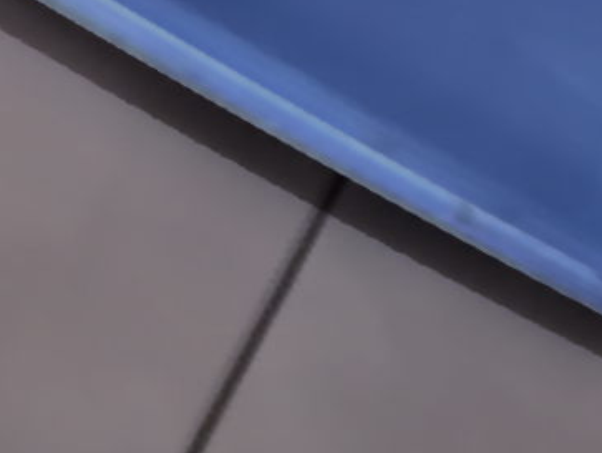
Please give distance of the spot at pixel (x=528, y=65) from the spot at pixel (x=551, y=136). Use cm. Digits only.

2.6

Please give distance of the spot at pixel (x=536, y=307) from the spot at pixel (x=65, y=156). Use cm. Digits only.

14.0

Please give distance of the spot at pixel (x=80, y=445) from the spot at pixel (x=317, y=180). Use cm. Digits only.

10.0

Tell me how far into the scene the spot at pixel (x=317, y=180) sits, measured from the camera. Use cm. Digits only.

27.3

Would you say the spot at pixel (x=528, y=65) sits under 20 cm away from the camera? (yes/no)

no

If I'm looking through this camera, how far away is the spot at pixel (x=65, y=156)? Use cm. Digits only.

25.3

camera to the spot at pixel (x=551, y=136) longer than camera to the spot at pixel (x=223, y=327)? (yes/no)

yes

